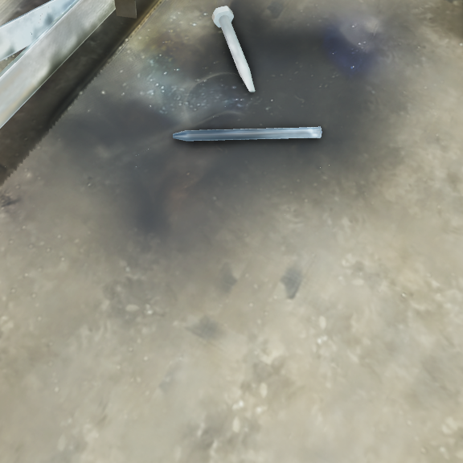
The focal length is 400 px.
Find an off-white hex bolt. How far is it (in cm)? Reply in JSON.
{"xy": [225, 18], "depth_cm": 64.1}
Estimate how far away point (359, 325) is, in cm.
50.0
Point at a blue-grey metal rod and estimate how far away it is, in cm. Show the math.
Location: (292, 133)
Endpoints: (172, 135), (321, 132)
Size in the image = √((321 - 172)² + (135 - 132)²) = 149 px
Actual size ≈ 21.5 cm
Distance = focal length · actual size / size in the image = 400 · 21.5 / 149 = 57.7 cm
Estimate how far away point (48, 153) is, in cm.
57.0
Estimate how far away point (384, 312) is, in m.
0.507
